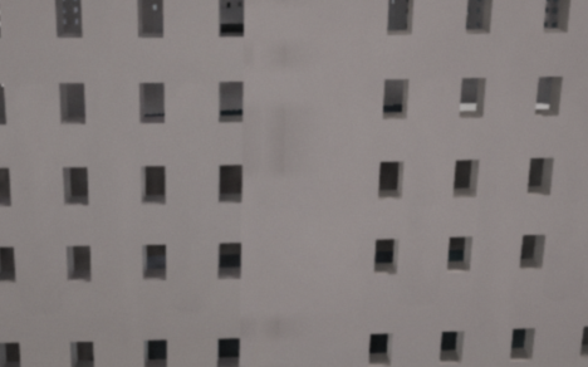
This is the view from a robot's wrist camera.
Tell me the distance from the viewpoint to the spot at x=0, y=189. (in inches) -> 12.3 inches
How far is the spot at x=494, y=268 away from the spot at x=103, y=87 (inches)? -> 1.1 inches
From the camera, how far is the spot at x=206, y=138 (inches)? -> 2.0 inches
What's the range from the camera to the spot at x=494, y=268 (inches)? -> 2.1 inches
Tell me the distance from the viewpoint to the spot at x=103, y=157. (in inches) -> 2.0 inches
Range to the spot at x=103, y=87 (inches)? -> 2.0 inches
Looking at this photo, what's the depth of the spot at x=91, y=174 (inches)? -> 2.0 inches
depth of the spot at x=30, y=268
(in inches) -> 2.1 inches
